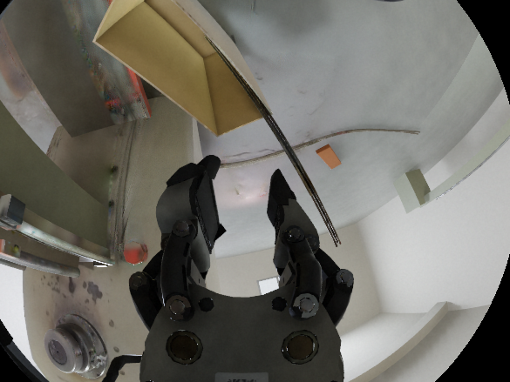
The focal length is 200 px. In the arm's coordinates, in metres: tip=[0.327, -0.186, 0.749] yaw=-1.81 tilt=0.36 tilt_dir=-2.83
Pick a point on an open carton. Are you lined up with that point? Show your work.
Open carton: pixel (174, 65)
Going straight down, the gripper lands at: (196, 3)
Offset right in the picture ≈ -0.082 m
Offset up in the picture ≈ -0.099 m
Picture right, in the arm's axes = (cos(yaw), sin(yaw)) = (cos(-1.81), sin(-1.81)) = (-0.237, -0.972)
Picture up, in the arm's axes = (-sin(yaw), cos(yaw)) = (0.972, -0.237)
Move = offset right × picture right + offset up × picture up = -0.082 × (-0.237, -0.972) + (-0.099) × (0.972, -0.237) = (-0.077, 0.103) m
Target = tip + move = (0.327, -0.186) + (-0.077, 0.103) = (0.250, -0.083) m
Distance to move = √((-0.077)² + 0.103²) = 0.129 m
Lined up (within 0.02 m)? 0.129 ≥ 0.02, so no
